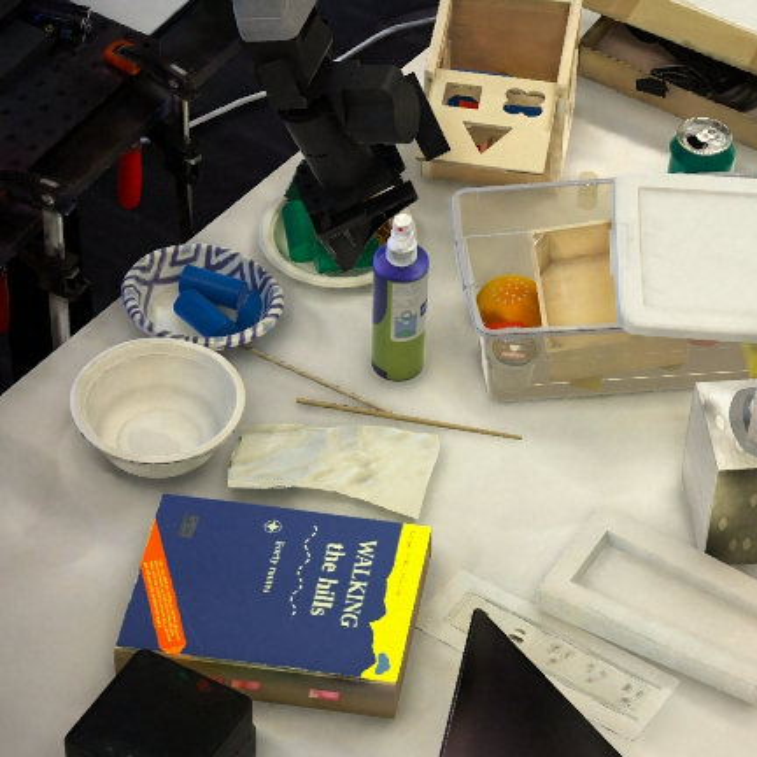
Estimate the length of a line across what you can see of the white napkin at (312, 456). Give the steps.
True size ≈ 18.0 cm
Edge pixels: (236, 444), (429, 476)
Size in the image = √((429 − 236)² + (476 − 444)²) = 196 px
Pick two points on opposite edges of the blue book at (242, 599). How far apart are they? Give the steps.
True size ≈ 24.2 cm
Edge pixels: (135, 584), (415, 624)
Size in the image = √((415 − 135)² + (624 − 584)²) = 283 px
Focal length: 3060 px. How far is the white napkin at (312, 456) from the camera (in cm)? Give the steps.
Distance = focal length × true size / size in the image = 3060 × 18.0 / 196 = 281.0 cm
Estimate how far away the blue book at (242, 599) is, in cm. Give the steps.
Distance = focal length × true size / size in the image = 3060 × 24.2 / 283 = 261.7 cm
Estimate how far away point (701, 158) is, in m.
2.952
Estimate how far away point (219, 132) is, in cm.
421.4
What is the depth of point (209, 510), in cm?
267.9
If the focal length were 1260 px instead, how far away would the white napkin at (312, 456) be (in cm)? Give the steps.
Distance = focal length × true size / size in the image = 1260 × 18.0 / 196 = 115.7 cm
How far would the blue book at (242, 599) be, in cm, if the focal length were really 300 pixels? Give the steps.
Distance = focal length × true size / size in the image = 300 × 24.2 / 283 = 25.7 cm
